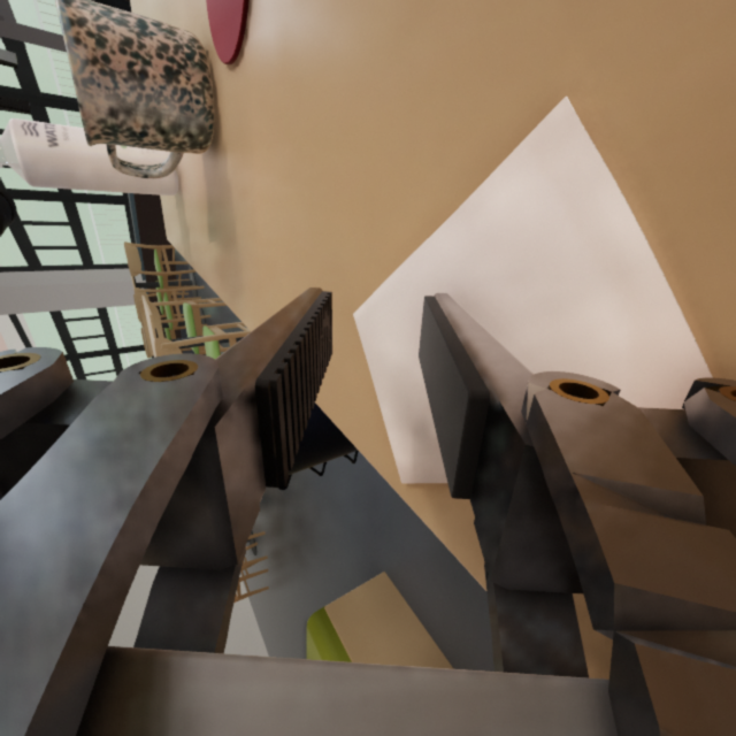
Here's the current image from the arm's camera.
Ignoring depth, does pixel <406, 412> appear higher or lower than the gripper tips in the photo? lower
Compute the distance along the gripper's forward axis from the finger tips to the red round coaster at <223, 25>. 183 mm
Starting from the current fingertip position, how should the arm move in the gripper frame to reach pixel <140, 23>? 168 mm left, then 149 mm up, then 208 mm forward
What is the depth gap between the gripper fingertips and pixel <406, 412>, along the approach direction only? 14 mm
